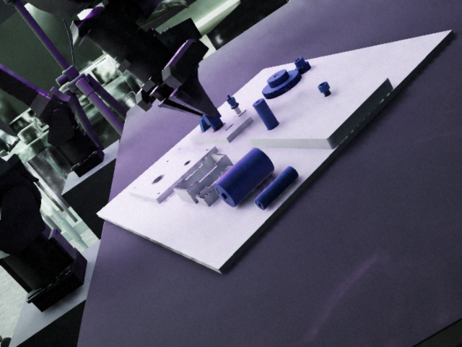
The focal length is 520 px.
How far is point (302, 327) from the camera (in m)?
0.343
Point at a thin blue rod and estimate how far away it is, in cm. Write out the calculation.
Location: (261, 198)
Edges: (257, 206), (295, 169)
Apparent size = sqrt((295 - 257)^2 + (206 - 169)^2) = 53 px
Physical size ≈ 5.2 cm
Depth = focal length * physical size / apparent size = 520 * 5.2 / 53 = 51.0 cm
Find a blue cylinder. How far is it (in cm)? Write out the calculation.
Location: (266, 116)
Edges: (257, 100), (274, 127)
Apparent size = sqrt((274 - 257)^2 + (127 - 100)^2) = 32 px
Physical size ≈ 3.8 cm
Depth = focal length * physical size / apparent size = 520 * 3.8 / 32 = 61.8 cm
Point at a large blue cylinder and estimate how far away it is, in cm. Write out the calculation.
Location: (234, 189)
Edges: (220, 198), (267, 156)
Apparent size = sqrt((267 - 220)^2 + (198 - 156)^2) = 63 px
Physical size ≈ 6.4 cm
Depth = focal length * physical size / apparent size = 520 * 6.4 / 63 = 52.8 cm
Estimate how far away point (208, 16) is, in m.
2.320
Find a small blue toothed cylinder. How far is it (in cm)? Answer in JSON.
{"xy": [304, 69], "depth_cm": 76.0}
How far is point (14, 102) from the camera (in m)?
2.210
